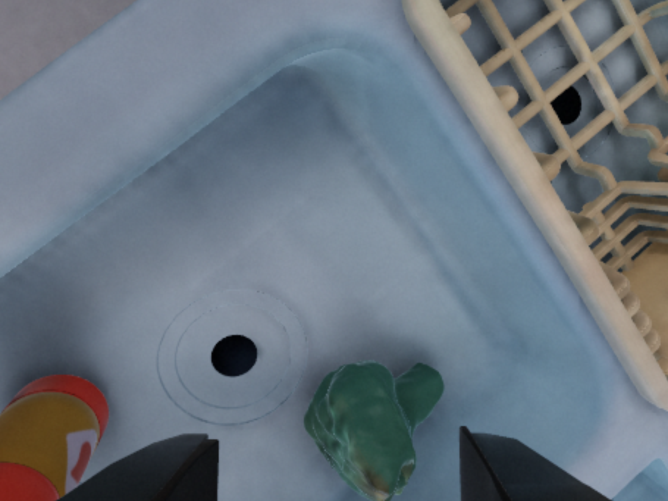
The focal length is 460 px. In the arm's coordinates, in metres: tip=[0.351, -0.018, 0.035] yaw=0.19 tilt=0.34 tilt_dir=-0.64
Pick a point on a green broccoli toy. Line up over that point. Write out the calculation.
Green broccoli toy: at (364, 447)
Where the gripper would land: (288, 317)
Error right in the picture ≈ 0.020 m
Error up in the picture ≈ -0.029 m
Picture right, in the arm's axes = (cos(yaw), sin(yaw)) = (cos(0.19), sin(0.19)) = (0.982, 0.189)
Picture up, in the arm's axes = (-sin(yaw), cos(yaw)) = (-0.189, 0.982)
Move = error right · picture right + error up · picture up = 0.020 · (0.982, 0.189) + (-0.029) · (-0.189, 0.982) = (0.025, -0.025) m
New position = tip + move = (0.351, -0.018) + (0.025, -0.025) = (0.376, -0.043) m
Length of the move = √(0.025² + (-0.025)²) = 0.035 m
Lined up before the move (within 0.02 m)? 0.035 ≥ 0.02, so no
